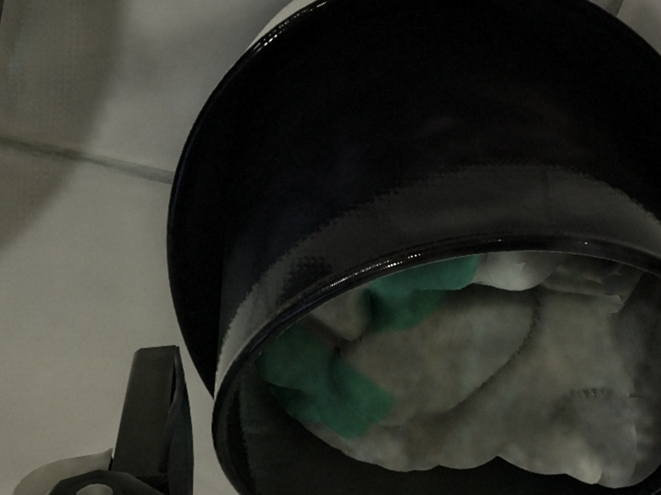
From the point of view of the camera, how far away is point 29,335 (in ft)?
0.735

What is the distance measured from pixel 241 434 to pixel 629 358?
6.1cm

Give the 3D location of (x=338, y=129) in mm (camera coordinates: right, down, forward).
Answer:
(1, -17, 156)

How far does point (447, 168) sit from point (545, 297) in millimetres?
34

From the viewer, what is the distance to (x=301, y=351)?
0.160 m

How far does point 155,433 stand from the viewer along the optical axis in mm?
130

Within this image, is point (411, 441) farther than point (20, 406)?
No

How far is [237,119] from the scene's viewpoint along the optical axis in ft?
0.658

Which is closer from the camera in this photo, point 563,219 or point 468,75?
point 563,219

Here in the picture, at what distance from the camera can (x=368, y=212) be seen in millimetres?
139

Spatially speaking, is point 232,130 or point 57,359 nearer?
point 232,130

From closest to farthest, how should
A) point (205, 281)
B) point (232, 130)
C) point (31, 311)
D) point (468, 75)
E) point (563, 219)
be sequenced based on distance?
point (563, 219)
point (468, 75)
point (205, 281)
point (232, 130)
point (31, 311)

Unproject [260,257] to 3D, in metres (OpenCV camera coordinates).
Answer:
(-0.010, 0.001, 0.150)

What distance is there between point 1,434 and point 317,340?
108mm

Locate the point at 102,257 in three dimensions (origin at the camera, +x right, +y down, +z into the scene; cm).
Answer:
(-4.7, 0.2, 21.7)

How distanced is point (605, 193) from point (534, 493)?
2.65 inches

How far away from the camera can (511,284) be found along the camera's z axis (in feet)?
0.501

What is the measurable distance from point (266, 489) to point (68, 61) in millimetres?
87

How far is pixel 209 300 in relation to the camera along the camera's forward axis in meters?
0.181

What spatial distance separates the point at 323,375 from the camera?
0.164m

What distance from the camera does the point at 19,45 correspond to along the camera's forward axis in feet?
0.633

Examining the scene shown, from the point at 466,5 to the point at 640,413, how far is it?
0.266 feet

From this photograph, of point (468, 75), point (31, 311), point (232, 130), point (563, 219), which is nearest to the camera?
point (563, 219)
